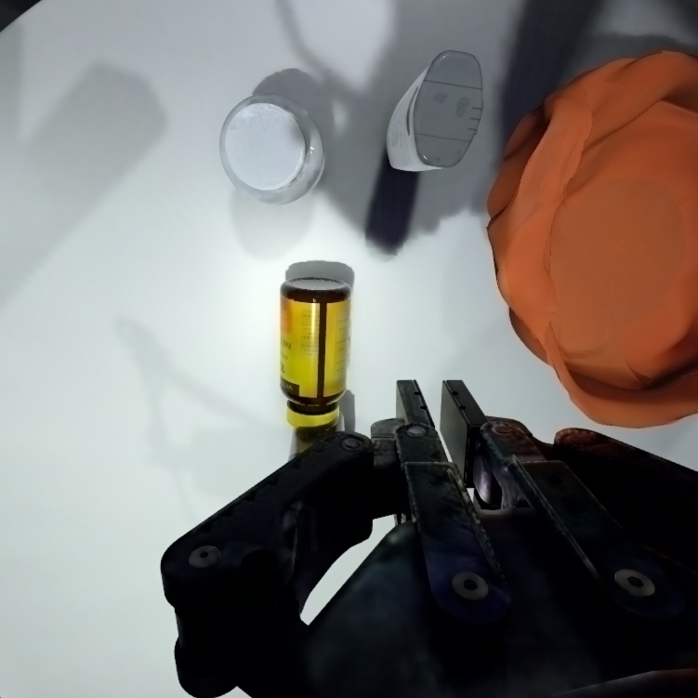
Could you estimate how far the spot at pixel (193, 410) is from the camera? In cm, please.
approximately 37.9 cm
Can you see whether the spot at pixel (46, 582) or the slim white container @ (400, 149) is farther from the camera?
the spot at pixel (46, 582)
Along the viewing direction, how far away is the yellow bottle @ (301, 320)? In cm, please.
approximately 30.5 cm
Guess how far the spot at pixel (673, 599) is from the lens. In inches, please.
approximately 2.6 in
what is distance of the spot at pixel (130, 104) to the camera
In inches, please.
approximately 11.8 in
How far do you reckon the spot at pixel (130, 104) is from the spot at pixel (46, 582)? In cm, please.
approximately 42.9 cm
